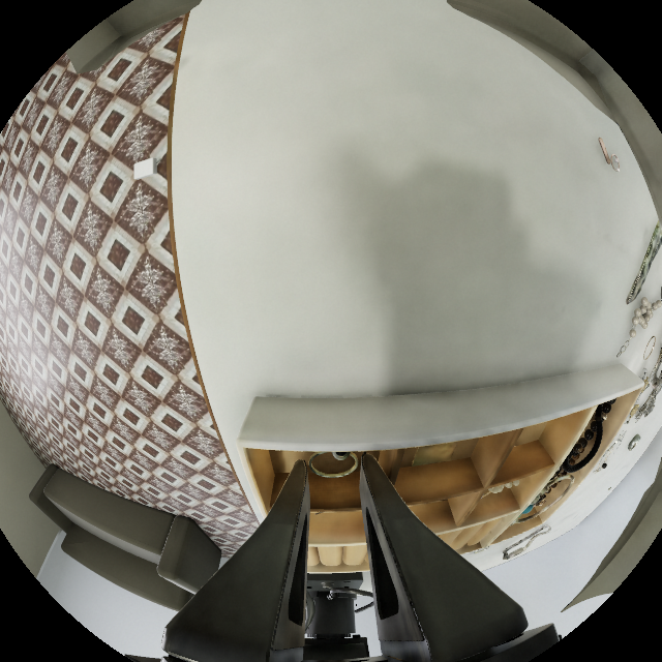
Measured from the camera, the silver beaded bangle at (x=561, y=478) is 109 mm away.
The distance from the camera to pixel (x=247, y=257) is 72 mm.
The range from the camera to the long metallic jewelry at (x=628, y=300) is 75 mm.
